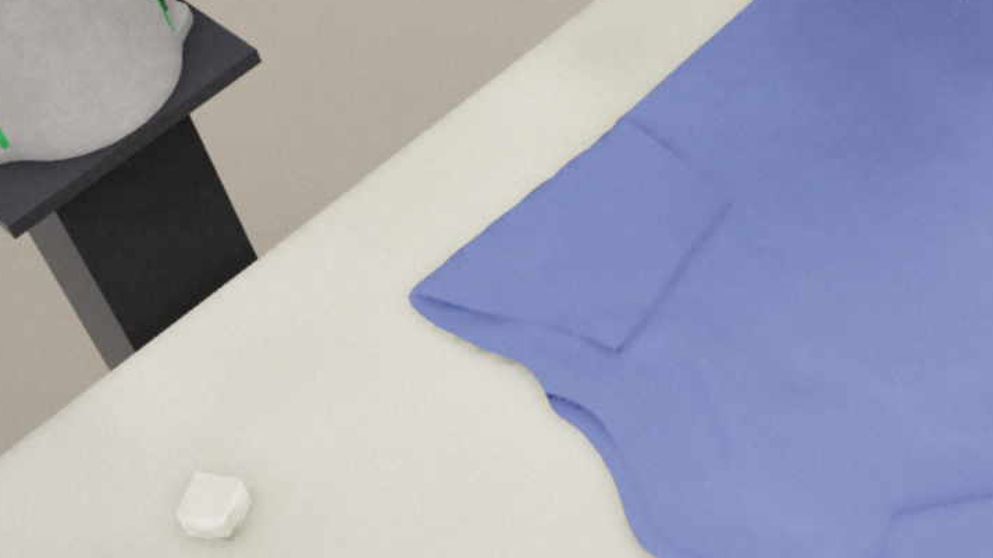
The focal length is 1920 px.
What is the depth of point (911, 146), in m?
1.180
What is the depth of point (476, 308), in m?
1.144
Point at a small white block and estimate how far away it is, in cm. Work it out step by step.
Location: (217, 497)
Endpoints: (181, 501), (245, 512)
Span in pixels = sqrt((245 - 181)^2 + (512 - 501)^2) = 65 px
Physical span ≈ 3.6 cm
Depth = focal length * physical span / span in pixels = 1920 * 3.6 / 65 = 106.3 cm
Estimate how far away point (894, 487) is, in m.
1.006
